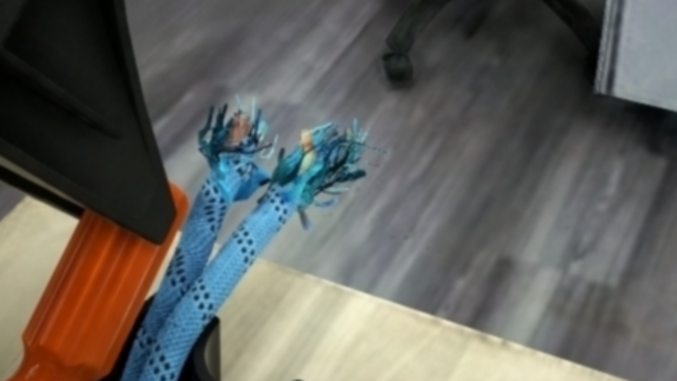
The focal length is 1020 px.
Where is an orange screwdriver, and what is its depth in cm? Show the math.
Pixel: (78, 325)
Endpoints: (40, 298), (125, 340)
Size in pixels = sqrt((125 - 40)^2 + (340 - 298)^2) = 95 px
Actual size: about 2.9 cm
Distance from the camera = focal length * actual size / size in pixels = 1020 * 2.9 / 95 = 31.1 cm
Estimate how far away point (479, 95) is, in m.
1.911
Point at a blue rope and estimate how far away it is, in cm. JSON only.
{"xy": [208, 290], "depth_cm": 35.5}
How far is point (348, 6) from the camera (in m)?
2.149
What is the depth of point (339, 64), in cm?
200.3
